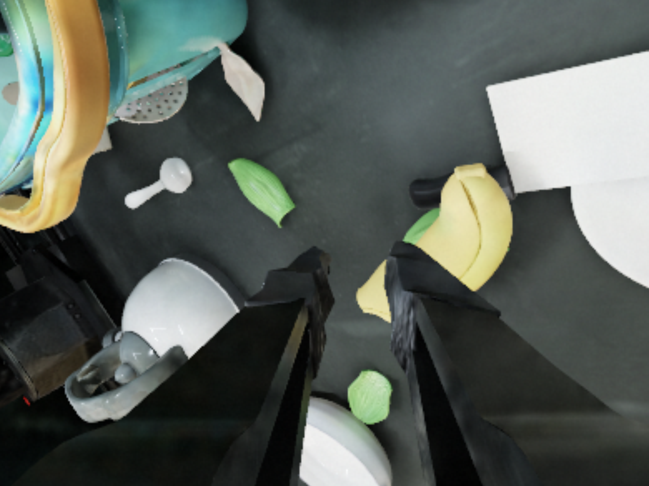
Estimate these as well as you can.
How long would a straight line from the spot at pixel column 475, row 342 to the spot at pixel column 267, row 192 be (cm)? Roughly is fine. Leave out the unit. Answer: 21
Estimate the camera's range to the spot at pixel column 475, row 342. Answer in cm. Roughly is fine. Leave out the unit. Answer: 6
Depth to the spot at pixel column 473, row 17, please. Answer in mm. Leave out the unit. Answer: 145
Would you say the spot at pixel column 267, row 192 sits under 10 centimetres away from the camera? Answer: no
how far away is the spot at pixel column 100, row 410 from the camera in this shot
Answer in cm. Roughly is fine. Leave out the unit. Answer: 30
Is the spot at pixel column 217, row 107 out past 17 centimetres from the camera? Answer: yes
